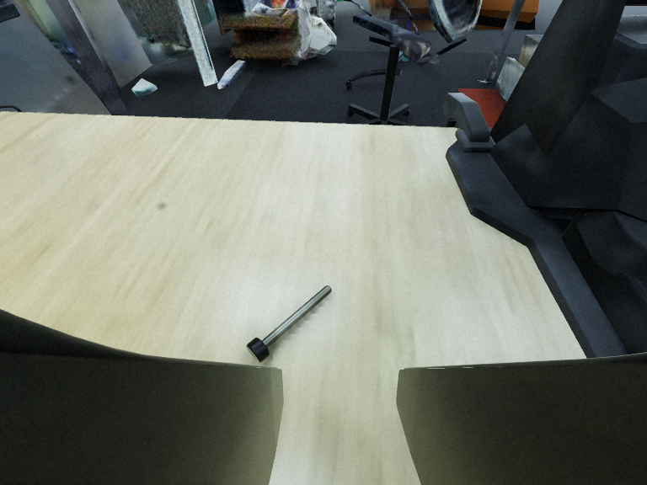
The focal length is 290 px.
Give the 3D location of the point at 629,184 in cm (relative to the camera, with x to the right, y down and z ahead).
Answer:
(12.8, -2.4, 12.1)

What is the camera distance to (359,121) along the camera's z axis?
1803mm

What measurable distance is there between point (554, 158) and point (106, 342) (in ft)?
0.795

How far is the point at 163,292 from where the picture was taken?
0.482 ft

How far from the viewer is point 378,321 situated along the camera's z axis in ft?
0.443

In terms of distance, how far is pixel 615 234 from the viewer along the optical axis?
121 mm

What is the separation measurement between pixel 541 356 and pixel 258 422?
128 millimetres

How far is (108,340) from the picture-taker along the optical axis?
131 mm

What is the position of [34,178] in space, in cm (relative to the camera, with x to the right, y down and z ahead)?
(-21.2, -4.7, 21.2)

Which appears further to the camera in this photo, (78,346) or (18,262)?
(18,262)

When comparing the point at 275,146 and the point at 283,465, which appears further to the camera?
the point at 275,146

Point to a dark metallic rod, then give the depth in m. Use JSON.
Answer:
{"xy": [259, 349], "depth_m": 0.117}

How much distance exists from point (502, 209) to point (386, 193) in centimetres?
7.0

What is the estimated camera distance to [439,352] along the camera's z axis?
12.5 cm

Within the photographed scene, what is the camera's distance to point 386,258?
15.9cm

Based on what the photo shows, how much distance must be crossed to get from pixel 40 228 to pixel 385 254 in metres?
0.210

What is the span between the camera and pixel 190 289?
0.485 feet
